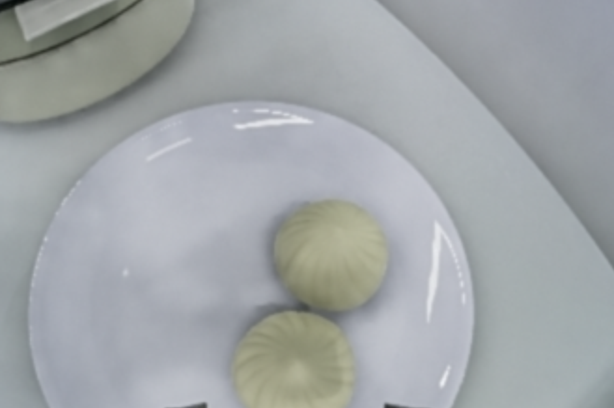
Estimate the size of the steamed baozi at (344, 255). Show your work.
Real size ≈ 7.5 cm
Endpoints: (274, 255), (388, 255)
Apparent size = 388 - 274 = 114 px
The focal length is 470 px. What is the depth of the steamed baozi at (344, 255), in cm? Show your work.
Distance = focal length × real size / apparent size = 470 × 7.5 / 114 = 30.9 cm
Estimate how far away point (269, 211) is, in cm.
34.9
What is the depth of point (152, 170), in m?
0.352
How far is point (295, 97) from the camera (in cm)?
39.9
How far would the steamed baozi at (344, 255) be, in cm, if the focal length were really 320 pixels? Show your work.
Distance = focal length × real size / apparent size = 320 × 7.5 / 114 = 21.1 cm
